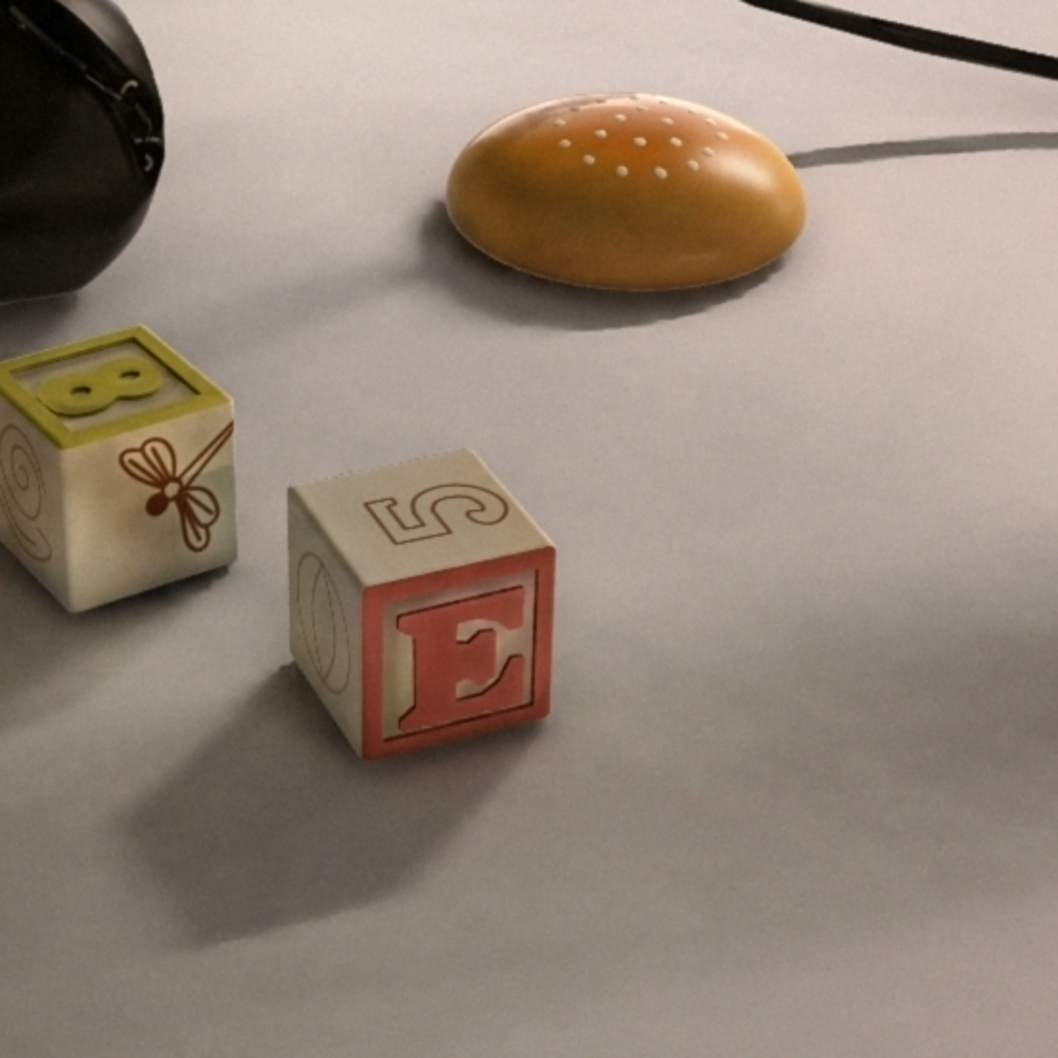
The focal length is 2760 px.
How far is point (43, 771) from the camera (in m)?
0.39
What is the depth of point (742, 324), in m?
0.52
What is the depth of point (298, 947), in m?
0.36
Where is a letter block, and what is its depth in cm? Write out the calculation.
Pixel: (94, 432)
Edge pixels: (77, 341), (144, 590)
Size in the image = √((144 − 77)² + (590 − 341)²) = 258 px
Actual size ≈ 4.1 cm
Distance from the camera = focal length × actual size ÷ size in the image = 2760 × 4.1 ÷ 258 = 43.9 cm
